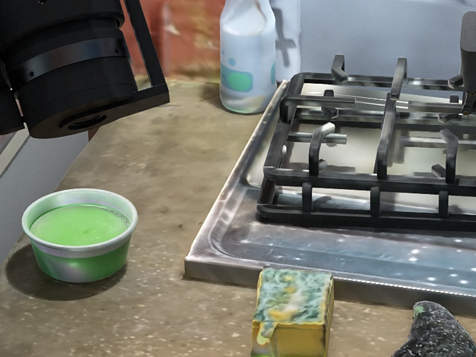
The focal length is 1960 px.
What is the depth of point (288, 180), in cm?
206.9
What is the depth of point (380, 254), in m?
2.034
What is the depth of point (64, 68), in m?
1.375
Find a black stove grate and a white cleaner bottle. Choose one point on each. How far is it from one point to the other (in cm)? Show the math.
Black stove grate: at (339, 74), depth ≈ 219.9 cm
White cleaner bottle: at (256, 67), depth ≈ 229.0 cm
Gap in the image plane ≈ 10.0 cm
Depth gap = 229.0 − 219.9 = 9.1 cm
Straight-line distance = √(gap in the image plane² + depth gap²) = √(10.0² + 9.1²) = 13.5 cm
